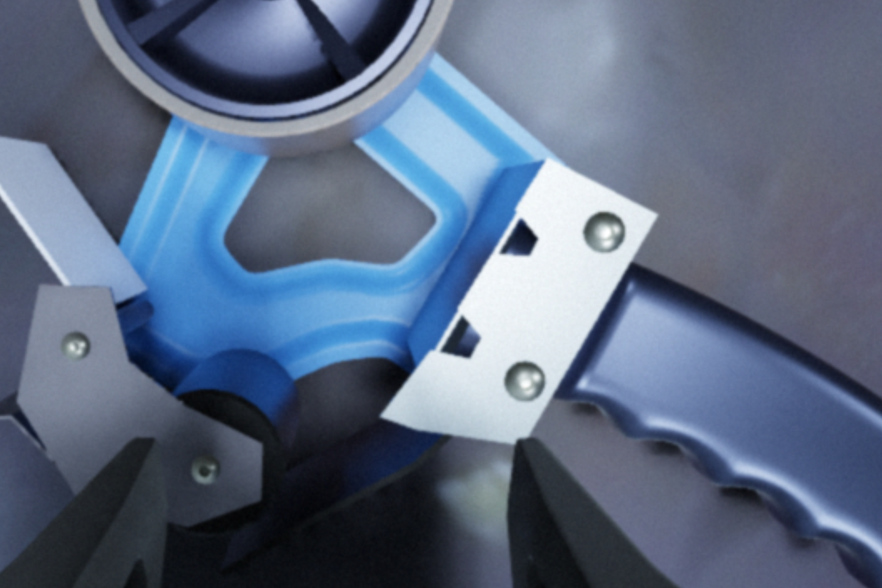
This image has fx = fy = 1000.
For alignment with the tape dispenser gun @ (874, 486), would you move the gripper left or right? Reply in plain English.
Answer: Right, as far as I can tell.
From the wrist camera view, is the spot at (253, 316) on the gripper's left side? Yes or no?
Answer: Yes.
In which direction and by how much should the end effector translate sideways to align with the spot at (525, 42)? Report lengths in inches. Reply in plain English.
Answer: Estimate: 1.9in right.
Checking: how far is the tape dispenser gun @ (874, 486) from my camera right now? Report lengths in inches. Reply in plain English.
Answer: Looks like 8.9in.
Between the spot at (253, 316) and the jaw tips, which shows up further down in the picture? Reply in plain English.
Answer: The jaw tips are further down in the picture.
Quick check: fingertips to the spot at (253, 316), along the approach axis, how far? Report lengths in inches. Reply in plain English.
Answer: 4.9in from the fingertips.
